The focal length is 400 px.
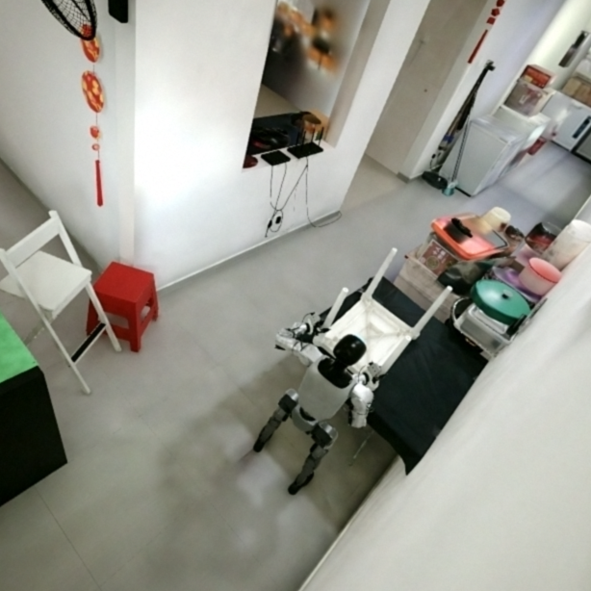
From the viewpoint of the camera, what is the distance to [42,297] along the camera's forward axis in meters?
2.022

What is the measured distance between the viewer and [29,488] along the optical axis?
2.040 metres

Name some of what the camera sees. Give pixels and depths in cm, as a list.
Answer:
- green pot lid (510,311): 236.8 cm
- red stool (117,277): 252.6 cm
- white high chair (38,274): 210.7 cm

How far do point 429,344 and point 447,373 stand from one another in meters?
0.212

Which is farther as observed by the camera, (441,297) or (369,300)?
(369,300)

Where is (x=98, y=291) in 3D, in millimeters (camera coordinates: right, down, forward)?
(-1172, -25, 2417)

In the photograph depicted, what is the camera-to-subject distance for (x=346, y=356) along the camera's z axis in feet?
5.027

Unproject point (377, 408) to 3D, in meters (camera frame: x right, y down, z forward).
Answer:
(0.422, 0.576, 2.050)

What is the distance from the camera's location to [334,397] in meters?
1.664

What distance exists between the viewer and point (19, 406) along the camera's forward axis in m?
1.585

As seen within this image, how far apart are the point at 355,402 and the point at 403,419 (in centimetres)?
52.8

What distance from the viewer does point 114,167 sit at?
233.5 centimetres

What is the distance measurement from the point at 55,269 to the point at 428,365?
2142 mm

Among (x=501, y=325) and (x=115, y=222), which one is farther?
(x=115, y=222)

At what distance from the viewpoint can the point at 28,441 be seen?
69.97 inches

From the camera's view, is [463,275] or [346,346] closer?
[346,346]

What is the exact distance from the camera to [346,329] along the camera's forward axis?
2.358 m

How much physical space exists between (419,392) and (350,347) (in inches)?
34.22
